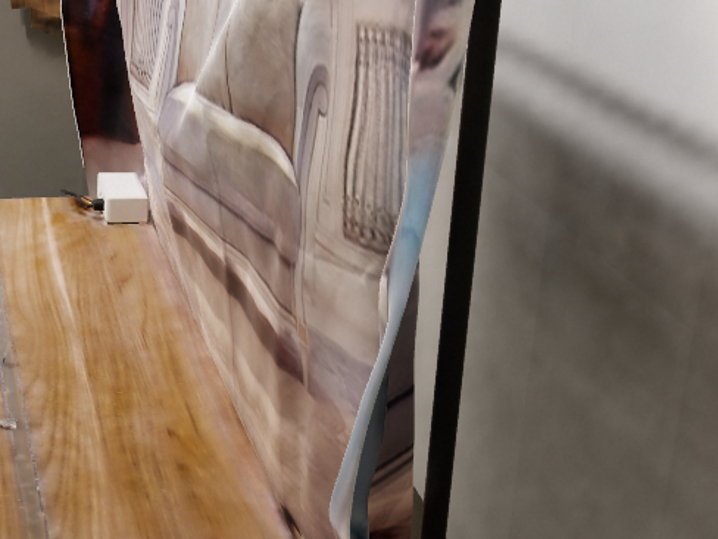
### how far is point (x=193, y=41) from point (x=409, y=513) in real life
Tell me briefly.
The estimated distance from point (x=193, y=41) to point (x=409, y=513) is 0.79 m.

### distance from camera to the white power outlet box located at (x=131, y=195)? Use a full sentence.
Looking through the camera, the white power outlet box located at (x=131, y=195) is about 2.24 m away.

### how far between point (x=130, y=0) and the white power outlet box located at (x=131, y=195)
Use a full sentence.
Point (x=130, y=0) and the white power outlet box located at (x=131, y=195) sit about 0.36 m from each other.

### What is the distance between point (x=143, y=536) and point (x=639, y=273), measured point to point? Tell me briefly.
The distance of point (x=143, y=536) from point (x=639, y=273) is about 1.03 m.

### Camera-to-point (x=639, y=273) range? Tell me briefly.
Point (x=639, y=273) lies at roughly 2.12 m from the camera.

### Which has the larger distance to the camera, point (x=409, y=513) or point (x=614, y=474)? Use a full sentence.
Of point (x=409, y=513) and point (x=614, y=474), the one with the larger depth is point (x=614, y=474).

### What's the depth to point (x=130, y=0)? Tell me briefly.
Point (x=130, y=0) appears at a camera distance of 2.02 m.

